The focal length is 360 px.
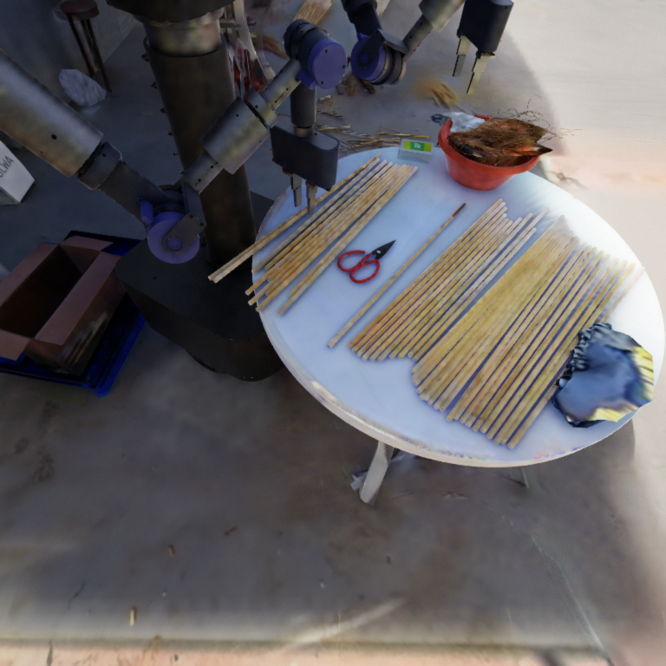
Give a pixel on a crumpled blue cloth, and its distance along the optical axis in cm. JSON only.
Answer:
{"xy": [601, 389], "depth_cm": 61.1}

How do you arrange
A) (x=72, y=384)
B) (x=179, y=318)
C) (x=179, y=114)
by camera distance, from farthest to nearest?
(x=72, y=384) → (x=179, y=318) → (x=179, y=114)

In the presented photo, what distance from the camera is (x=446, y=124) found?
966 mm

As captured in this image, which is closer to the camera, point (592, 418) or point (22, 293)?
point (592, 418)

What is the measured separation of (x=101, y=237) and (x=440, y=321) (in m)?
1.53

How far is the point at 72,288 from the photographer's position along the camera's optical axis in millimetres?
1204

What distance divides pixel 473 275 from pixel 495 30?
1.763ft

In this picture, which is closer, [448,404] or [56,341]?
[448,404]

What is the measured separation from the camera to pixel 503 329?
71.1 centimetres

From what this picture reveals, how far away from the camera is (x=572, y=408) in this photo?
60.5 centimetres

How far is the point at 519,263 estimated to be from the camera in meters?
0.81

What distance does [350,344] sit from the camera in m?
0.68

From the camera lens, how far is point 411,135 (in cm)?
241.3

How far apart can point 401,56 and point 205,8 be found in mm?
461

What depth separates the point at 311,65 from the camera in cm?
53.0

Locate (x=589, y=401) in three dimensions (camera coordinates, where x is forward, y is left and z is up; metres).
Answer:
(0.608, -0.430, -0.114)

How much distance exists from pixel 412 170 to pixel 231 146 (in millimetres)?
574

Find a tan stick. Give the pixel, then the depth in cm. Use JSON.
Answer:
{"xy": [372, 342], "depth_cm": 68.2}

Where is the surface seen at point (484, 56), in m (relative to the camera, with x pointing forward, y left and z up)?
(0.834, -0.349, 0.636)
